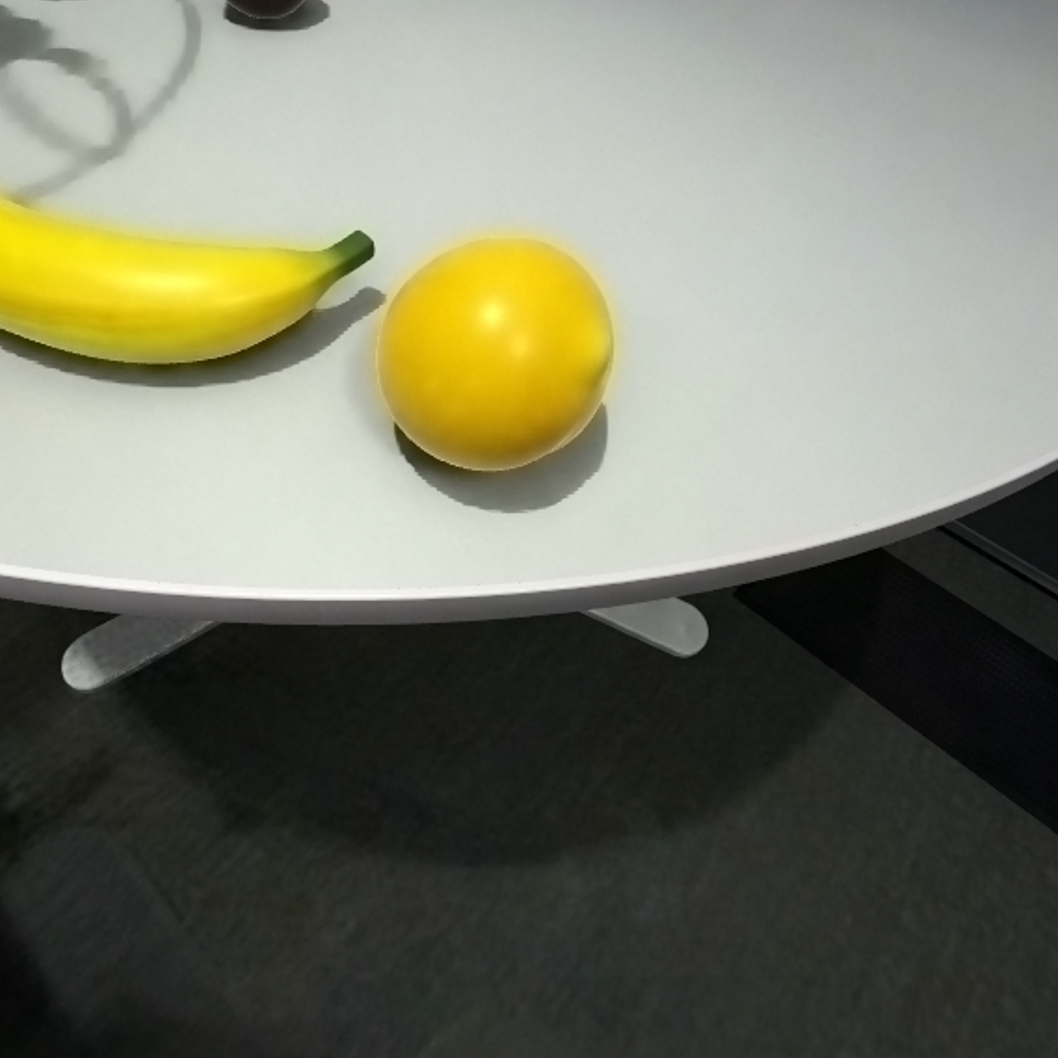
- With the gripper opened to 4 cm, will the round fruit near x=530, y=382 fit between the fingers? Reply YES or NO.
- NO.
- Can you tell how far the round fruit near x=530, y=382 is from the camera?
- About 14.0 cm.
